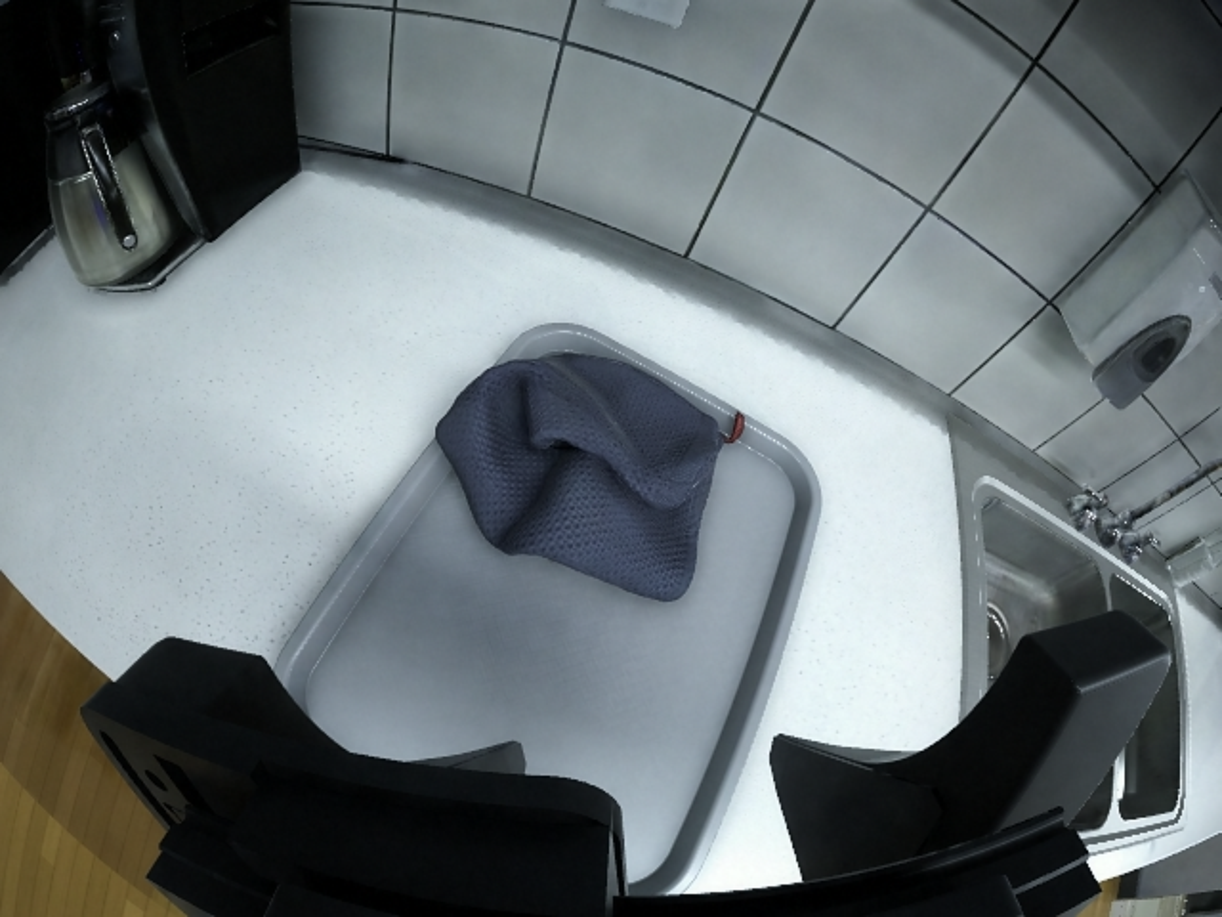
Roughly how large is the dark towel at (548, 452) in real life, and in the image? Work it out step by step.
Real span ≈ 21.0 cm
Edge pixels: (443, 416), (705, 506)
Span in pixels = sqrt((705 - 443)^2 + (506 - 416)^2) = 277 px
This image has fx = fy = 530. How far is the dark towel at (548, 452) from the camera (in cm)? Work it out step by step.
Distance from the camera = focal length * real span / span in pixels = 530 * 21.0 / 277 = 40.2 cm
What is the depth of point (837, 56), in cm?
34.8
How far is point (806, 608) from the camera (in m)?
0.409
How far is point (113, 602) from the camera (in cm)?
25.5
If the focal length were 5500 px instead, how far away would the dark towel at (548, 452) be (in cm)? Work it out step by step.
Distance from the camera = focal length * real span / span in pixels = 5500 * 21.0 / 277 = 417.0 cm
